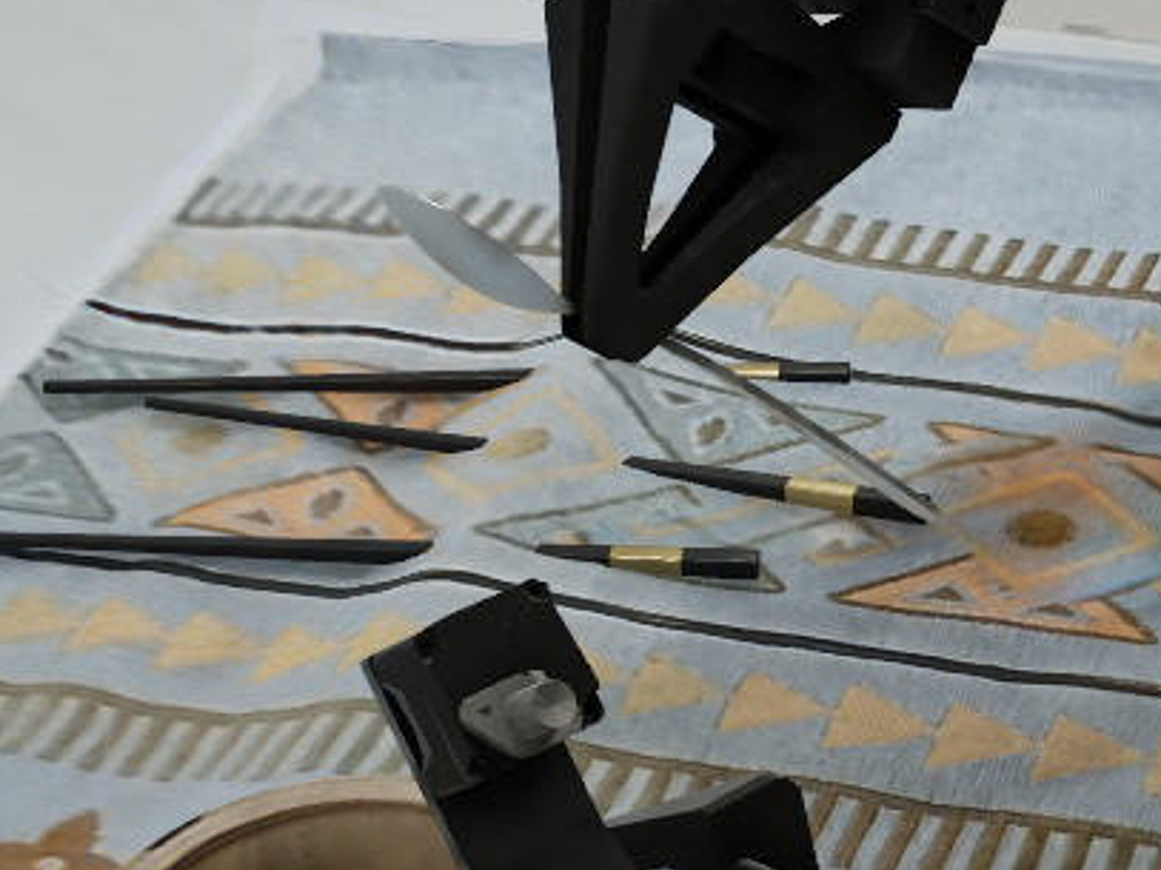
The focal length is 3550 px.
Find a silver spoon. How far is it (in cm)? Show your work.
Location: (472, 266)
Endpoints: (376, 193), (556, 313)
Apparent size = sqrt((556 - 376)**2 + (313 - 193)**2) = 216 px
Actual size ~ 4.6 cm
Distance from the camera = focal length * actual size / apparent size = 3550 * 4.6 / 216 = 75.6 cm
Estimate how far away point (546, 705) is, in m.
0.536
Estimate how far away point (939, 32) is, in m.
0.744
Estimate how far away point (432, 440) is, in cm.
101.8
